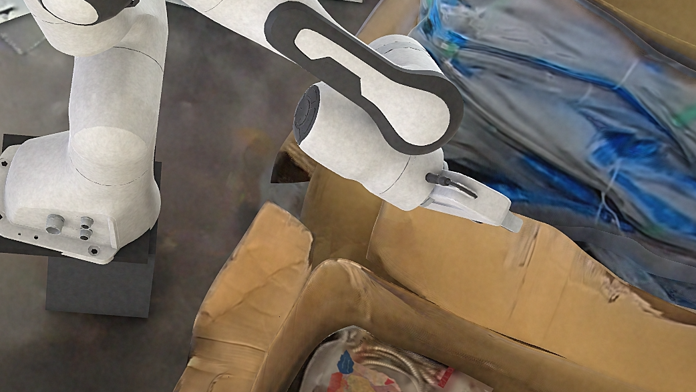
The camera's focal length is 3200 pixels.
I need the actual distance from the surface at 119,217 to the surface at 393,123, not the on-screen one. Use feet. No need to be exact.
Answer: 2 ft
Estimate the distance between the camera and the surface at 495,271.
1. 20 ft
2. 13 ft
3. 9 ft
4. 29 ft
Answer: 2
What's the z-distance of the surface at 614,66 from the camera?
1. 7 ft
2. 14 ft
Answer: 2
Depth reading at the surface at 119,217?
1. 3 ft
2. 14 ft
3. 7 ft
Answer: 2
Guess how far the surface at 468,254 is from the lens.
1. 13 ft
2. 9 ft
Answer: 1
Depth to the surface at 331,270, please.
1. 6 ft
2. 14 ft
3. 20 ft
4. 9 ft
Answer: 2
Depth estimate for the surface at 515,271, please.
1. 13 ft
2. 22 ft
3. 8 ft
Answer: 1
